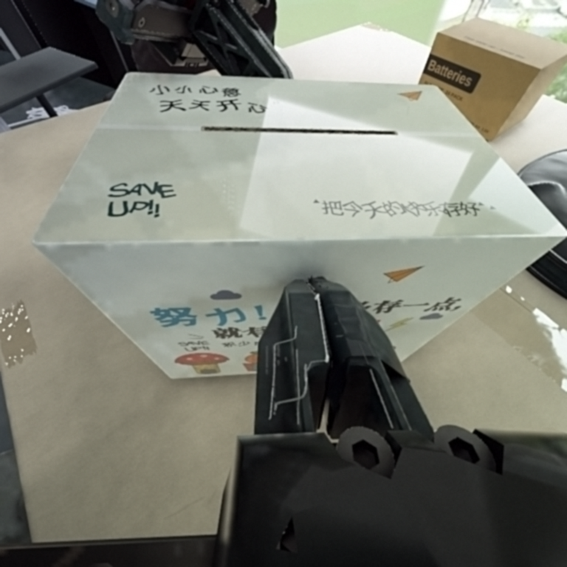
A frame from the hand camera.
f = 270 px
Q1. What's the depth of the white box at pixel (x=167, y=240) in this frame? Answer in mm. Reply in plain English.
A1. 81 millimetres or so.

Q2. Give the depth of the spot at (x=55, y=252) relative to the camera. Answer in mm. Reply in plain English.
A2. Estimated at 80 millimetres.

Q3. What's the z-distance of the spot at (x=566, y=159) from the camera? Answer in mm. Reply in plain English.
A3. The depth is 298 millimetres.

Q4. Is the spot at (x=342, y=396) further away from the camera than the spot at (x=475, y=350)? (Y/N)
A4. N

